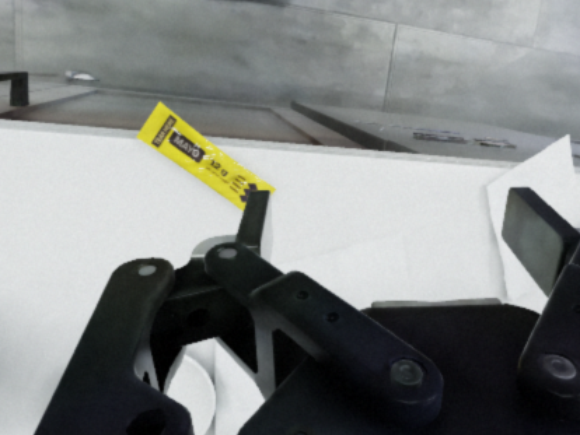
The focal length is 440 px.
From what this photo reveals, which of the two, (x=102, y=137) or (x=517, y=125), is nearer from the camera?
(x=102, y=137)

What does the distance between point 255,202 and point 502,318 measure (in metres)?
0.082

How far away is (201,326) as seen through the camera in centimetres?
11.8

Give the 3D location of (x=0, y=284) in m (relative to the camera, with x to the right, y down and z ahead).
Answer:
(-0.213, 0.047, 0.363)

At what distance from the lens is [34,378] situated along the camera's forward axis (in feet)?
1.289

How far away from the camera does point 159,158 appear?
35.1 cm

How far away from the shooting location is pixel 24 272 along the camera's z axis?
1.191 feet

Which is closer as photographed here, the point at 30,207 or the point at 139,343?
the point at 139,343

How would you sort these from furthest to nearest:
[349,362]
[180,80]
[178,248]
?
[180,80] > [178,248] > [349,362]

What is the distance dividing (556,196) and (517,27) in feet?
3.476

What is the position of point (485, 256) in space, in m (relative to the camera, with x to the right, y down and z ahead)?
(0.200, 0.039, 0.438)

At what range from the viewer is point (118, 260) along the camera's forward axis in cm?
37.3

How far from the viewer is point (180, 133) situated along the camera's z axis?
1.122 ft

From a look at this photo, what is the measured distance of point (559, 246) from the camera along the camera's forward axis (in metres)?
0.121

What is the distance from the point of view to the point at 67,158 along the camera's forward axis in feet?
1.117

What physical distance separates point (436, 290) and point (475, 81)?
1.044 metres

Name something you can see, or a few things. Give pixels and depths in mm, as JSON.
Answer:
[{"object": "yellow packet", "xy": [167, 143], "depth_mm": 343}]

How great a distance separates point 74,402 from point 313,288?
45mm
